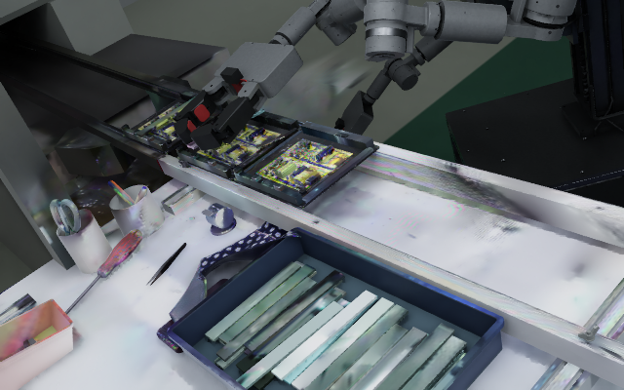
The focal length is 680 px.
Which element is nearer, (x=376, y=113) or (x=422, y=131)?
(x=422, y=131)

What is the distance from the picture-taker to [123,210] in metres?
1.337

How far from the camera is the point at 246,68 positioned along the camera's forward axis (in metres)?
1.410

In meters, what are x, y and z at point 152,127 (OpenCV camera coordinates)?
(-0.375, -0.159, 1.592)

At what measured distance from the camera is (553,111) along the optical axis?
196.4cm

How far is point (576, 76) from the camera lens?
186.6 cm

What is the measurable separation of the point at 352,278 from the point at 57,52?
5.809 feet

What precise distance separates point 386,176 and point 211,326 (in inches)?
17.54

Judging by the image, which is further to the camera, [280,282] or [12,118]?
[12,118]

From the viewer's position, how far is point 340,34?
1.505 m

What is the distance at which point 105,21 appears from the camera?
2.544m

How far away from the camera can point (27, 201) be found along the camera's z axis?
4.190ft

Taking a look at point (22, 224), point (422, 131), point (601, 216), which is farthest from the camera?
point (422, 131)

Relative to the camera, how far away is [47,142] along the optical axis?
1925 millimetres

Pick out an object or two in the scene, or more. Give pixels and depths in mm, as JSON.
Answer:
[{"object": "rail", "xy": [555, 213], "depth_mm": 995}, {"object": "white bar", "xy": [306, 346], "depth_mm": 968}, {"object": "circuit board panel", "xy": [310, 161], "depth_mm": 1281}, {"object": "red screwdriver", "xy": [128, 247], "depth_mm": 1318}]

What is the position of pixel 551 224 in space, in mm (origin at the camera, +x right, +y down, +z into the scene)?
(359, 45, 1016)

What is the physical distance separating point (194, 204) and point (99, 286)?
0.859ft

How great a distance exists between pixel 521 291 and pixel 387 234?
0.265 meters
